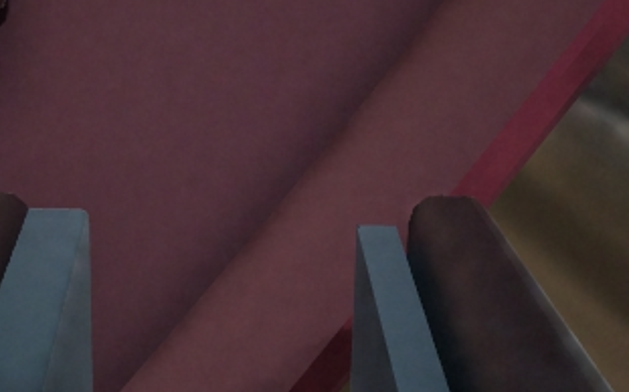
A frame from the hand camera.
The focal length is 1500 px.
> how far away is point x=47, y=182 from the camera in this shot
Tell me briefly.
In this image, the depth of point x=47, y=182 is roughly 0.152 m.
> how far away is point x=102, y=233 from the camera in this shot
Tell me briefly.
In this image, the depth of point x=102, y=233 is roughly 0.154 m.
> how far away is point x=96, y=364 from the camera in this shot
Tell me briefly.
In this image, the depth of point x=96, y=364 is roughly 0.155 m.
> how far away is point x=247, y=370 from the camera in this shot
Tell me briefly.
In this image, the depth of point x=247, y=370 is roughly 0.119 m.
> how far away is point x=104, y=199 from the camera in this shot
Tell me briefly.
In this image, the depth of point x=104, y=199 is roughly 0.153 m.
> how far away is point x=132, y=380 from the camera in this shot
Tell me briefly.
In this image, the depth of point x=132, y=380 is roughly 0.155 m.
